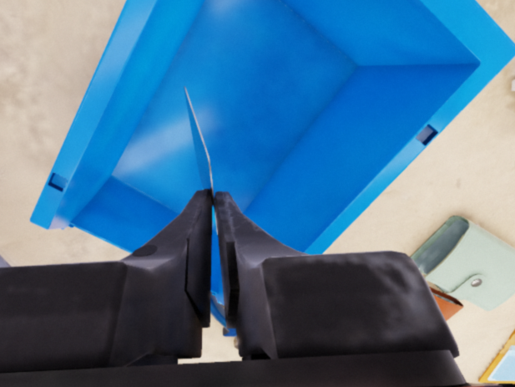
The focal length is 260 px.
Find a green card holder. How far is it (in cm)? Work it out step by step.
Pixel: (453, 254)
Opposite edges: (451, 295), (490, 233)
Apparent span = sqrt((490 - 451)^2 + (295 - 233)^2) = 73 px
Physical span ≈ 7.7 cm
Depth = focal length * physical span / apparent span = 260 * 7.7 / 73 = 27.4 cm
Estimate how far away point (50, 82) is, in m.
0.22
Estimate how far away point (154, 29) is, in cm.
12.2
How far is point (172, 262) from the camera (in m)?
0.06
